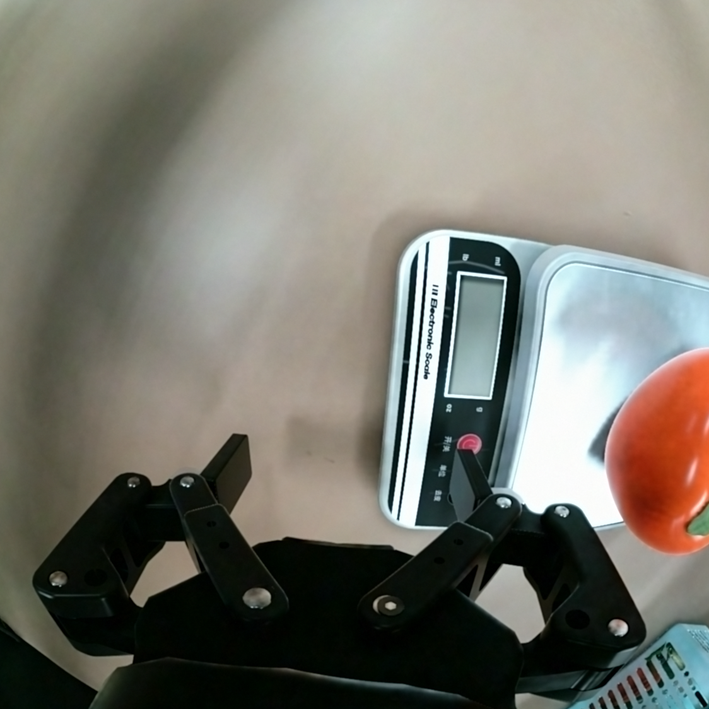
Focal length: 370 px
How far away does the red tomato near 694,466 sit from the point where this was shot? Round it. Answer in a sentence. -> The depth is 8 centimeters.
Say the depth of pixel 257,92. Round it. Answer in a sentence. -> It's about 15 centimeters away.
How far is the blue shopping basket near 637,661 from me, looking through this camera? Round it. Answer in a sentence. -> It's about 24 centimeters away.
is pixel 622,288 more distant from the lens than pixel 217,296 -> no
